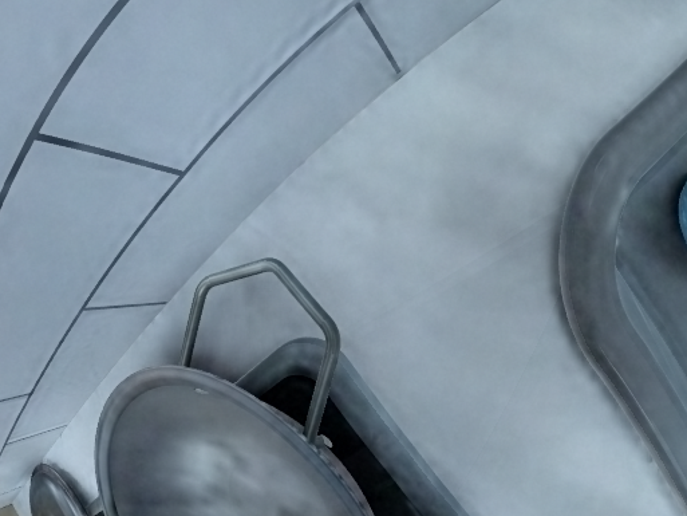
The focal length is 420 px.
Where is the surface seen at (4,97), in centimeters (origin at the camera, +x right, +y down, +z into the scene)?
(-4.6, -2.2, 4.1)

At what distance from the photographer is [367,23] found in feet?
0.257

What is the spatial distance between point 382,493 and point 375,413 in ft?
0.078

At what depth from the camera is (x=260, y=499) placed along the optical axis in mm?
111

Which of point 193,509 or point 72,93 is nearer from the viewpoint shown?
point 72,93

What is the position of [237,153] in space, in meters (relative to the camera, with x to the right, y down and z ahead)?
(-0.024, -0.024, 0.092)

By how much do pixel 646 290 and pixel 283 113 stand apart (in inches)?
5.77

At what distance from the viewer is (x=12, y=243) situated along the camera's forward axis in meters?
0.062

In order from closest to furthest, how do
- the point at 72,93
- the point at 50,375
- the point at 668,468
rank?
1. the point at 72,93
2. the point at 668,468
3. the point at 50,375

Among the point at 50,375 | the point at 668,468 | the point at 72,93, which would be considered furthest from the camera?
the point at 50,375

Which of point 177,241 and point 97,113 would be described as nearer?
point 97,113

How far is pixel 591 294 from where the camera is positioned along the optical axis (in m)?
0.083

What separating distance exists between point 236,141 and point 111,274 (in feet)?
0.153

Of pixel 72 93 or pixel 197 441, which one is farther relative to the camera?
pixel 197 441

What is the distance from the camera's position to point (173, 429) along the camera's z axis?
0.112 m

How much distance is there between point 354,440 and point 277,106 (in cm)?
8.4

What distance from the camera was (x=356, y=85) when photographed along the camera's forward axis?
97 mm

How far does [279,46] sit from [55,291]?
0.243 feet

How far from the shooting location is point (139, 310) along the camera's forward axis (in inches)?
4.80

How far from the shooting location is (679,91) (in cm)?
7.5

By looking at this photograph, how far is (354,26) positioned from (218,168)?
43 mm

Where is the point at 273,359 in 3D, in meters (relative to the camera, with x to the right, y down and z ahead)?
(-0.019, 0.028, 0.112)

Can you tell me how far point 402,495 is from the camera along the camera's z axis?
99 millimetres
